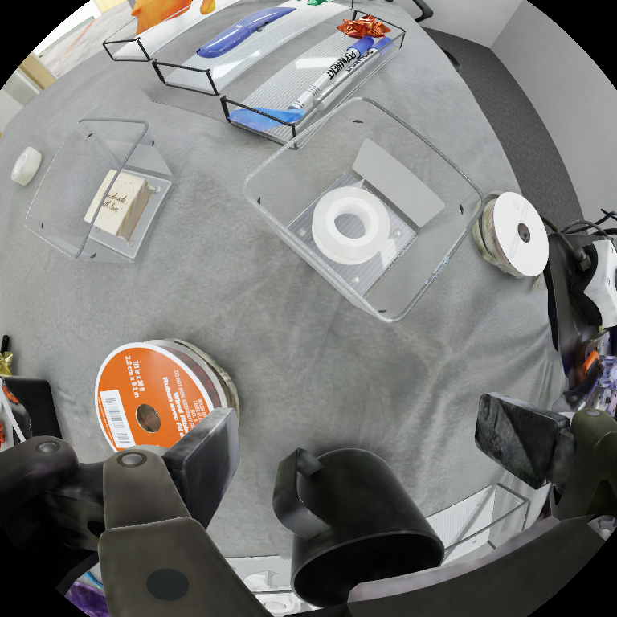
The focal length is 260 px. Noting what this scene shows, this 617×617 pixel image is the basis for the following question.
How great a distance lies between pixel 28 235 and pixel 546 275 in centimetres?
62.6

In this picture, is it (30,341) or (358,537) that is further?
(30,341)

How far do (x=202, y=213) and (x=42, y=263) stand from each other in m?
0.219

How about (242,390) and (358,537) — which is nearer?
(358,537)

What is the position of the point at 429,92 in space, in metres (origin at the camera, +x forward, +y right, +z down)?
(0.203, 0.139, -0.247)

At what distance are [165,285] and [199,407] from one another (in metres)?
0.101

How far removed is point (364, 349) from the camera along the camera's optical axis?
0.185 m

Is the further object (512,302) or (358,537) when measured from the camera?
(512,302)

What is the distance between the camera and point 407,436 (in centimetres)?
18.4

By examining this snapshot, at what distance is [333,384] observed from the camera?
18.6cm

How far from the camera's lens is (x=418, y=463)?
18.3 centimetres

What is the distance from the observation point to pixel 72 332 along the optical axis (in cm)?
18.0

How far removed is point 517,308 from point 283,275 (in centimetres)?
22.1

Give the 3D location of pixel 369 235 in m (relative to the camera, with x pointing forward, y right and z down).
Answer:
(0.168, 0.041, -0.049)

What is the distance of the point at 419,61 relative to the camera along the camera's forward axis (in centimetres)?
20.7

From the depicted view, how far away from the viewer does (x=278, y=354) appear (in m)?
0.185

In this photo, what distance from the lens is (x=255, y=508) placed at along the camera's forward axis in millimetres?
179
